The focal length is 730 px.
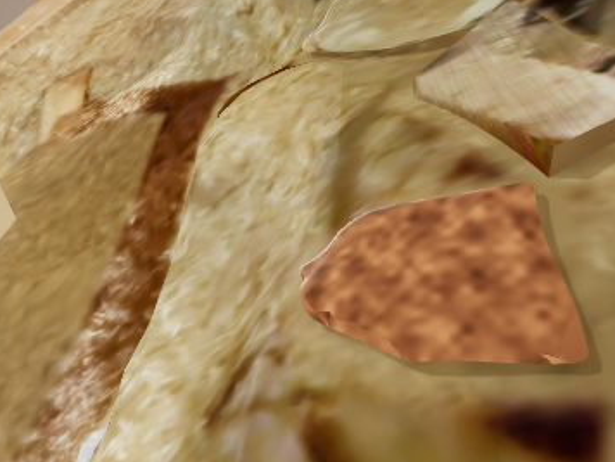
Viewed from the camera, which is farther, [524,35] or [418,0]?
[418,0]

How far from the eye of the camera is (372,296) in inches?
16.53

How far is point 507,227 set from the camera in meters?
0.421

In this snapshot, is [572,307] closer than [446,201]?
Yes

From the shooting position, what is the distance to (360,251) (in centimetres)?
45.3

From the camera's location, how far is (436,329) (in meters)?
0.389

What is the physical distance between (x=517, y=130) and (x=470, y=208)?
77 millimetres

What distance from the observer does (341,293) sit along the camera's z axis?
43.2cm

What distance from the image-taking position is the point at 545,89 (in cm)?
51.8

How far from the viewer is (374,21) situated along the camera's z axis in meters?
0.793

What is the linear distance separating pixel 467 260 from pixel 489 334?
1.96 inches

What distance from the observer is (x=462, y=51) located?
0.639 metres

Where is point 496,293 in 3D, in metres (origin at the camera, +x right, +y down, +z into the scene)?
(0.104, 0.034, 0.396)

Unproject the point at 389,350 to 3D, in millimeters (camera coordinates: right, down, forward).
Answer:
(46, 65, 398)

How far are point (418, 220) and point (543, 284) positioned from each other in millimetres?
88

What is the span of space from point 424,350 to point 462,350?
2.0cm
